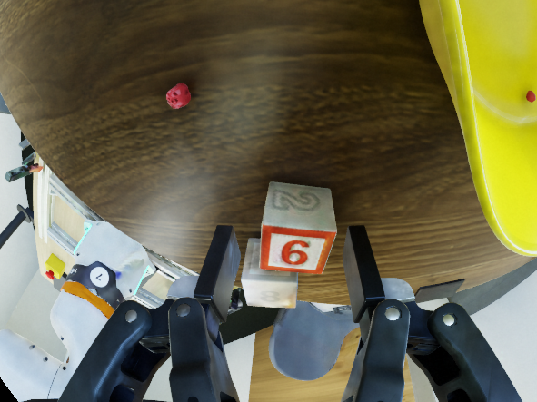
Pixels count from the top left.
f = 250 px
Please tell me the depth of the letter block at column 301, row 208 as seen from the camera.
Options: 162 mm | 103 mm
103 mm
Tell me how wide the letter block at column 301, row 208 is.
Options: 59 mm | 14 mm | 29 mm | 7 mm
29 mm
